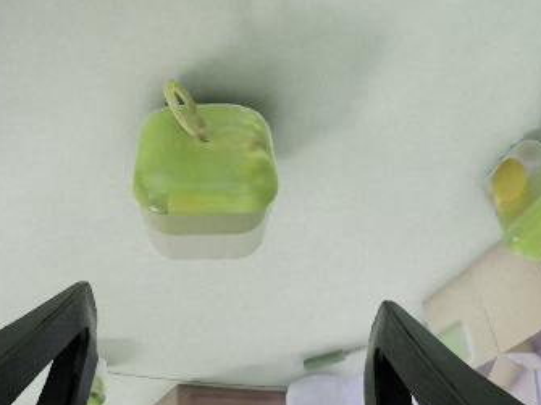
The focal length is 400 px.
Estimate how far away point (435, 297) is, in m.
0.258
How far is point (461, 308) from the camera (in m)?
0.233
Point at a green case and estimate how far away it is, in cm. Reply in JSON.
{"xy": [228, 178], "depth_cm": 11.4}
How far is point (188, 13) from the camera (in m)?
0.113
